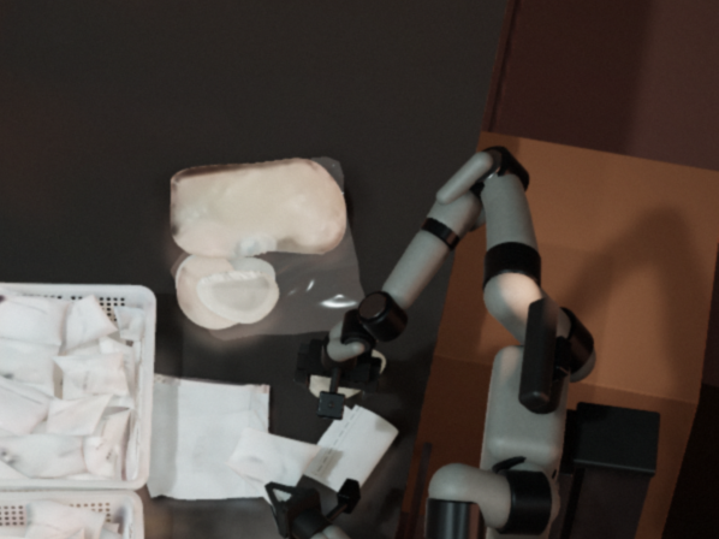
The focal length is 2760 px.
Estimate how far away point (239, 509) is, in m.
4.621
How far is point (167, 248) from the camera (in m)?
4.917
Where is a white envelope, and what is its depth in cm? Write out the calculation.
Location: (275, 460)
Opposite edges: (239, 437), (300, 478)
Size in pixels = sqrt((300 - 239)^2 + (478 - 437)^2) = 73 px
Real size ≈ 12.2 cm
Distance from the camera = focal length * real size / size in pixels = 2760 * 12.2 / 73 = 461.3 cm
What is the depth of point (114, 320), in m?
4.829
